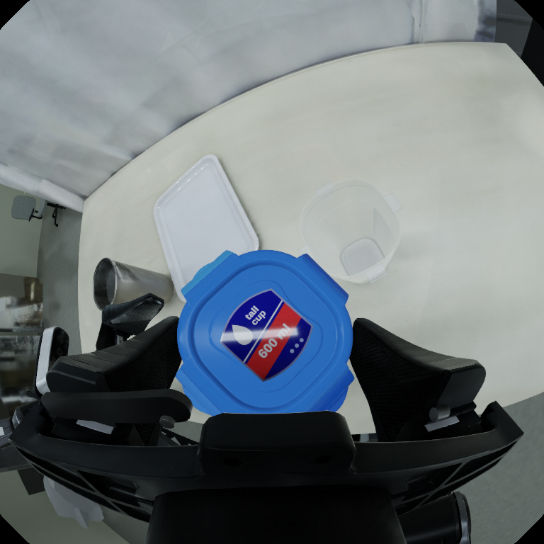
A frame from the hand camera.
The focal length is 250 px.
Check whether the distance from the camera to point x=435, y=202 exceeds 30 in. Reply YES or NO.
NO
Give me the range from the camera to the blue lid seen at x=300, y=337. (in inches) Tell me briefly.
4.6 in.
How far is it from point x=495, y=218 over to the blue lid seen at x=300, y=337? (in inches) Tell me briefly.
The distance is about 13.9 in.
Let me know the depth of point x=513, y=325. (in inches) Tell me briefly.
Point x=513, y=325 sits about 9.0 in away.
